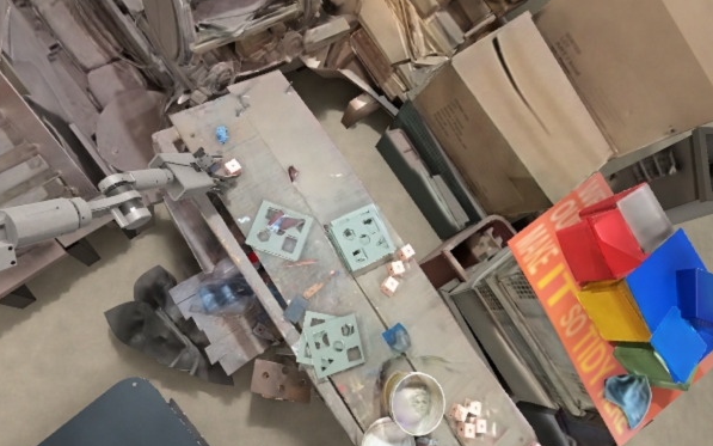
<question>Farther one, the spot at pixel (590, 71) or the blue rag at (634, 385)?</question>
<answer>The spot at pixel (590, 71)</answer>
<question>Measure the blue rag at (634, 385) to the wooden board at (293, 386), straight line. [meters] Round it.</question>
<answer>0.9 m</answer>
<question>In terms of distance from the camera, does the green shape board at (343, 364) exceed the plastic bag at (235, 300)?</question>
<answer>No</answer>
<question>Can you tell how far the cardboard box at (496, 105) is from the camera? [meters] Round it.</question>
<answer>1.4 m</answer>
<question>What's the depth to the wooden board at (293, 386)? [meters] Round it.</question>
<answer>1.3 m</answer>
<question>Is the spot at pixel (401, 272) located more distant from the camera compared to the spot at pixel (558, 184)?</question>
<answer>No</answer>
